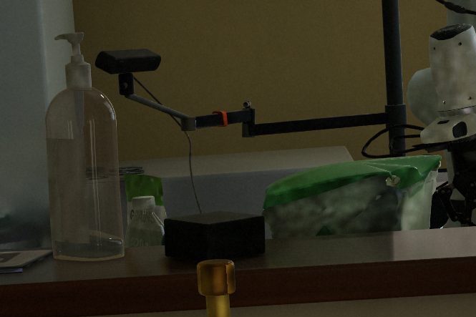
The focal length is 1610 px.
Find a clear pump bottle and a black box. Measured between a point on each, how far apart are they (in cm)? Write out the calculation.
Clear pump bottle: pixel (86, 158), depth ≈ 189.6 cm
Black box: pixel (203, 229), depth ≈ 183.4 cm
Difference across the image ≈ 16.3 cm
Depth difference = 189.6 − 183.4 = 6.2 cm
Distance = √(difference across the image² + depth difference²) = √(16.3² + 6.2²) = 17.4 cm
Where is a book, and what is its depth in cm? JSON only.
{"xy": [33, 256], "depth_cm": 196.2}
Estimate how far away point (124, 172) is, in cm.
417.4
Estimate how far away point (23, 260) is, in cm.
193.4
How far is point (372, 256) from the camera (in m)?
1.80
